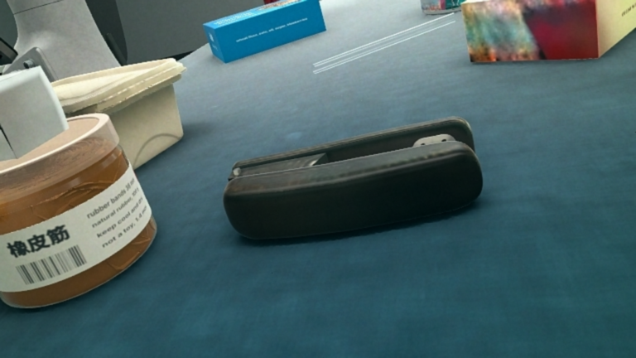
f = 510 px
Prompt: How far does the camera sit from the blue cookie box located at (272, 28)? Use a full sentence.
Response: The depth at the blue cookie box located at (272, 28) is 0.737 m.

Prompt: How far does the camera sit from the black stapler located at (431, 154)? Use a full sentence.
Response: The depth at the black stapler located at (431, 154) is 0.212 m.

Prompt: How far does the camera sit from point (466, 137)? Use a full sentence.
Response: The depth at point (466, 137) is 0.241 m.

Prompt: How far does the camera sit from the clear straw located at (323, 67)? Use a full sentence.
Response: The depth at the clear straw located at (323, 67) is 0.523 m.

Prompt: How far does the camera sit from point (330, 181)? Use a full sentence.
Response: The depth at point (330, 181) is 0.217 m.

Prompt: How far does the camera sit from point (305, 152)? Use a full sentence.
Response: The depth at point (305, 152) is 0.253 m.

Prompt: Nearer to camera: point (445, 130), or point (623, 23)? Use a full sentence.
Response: Point (445, 130) and point (623, 23) differ in depth, and the closer of them is point (445, 130).

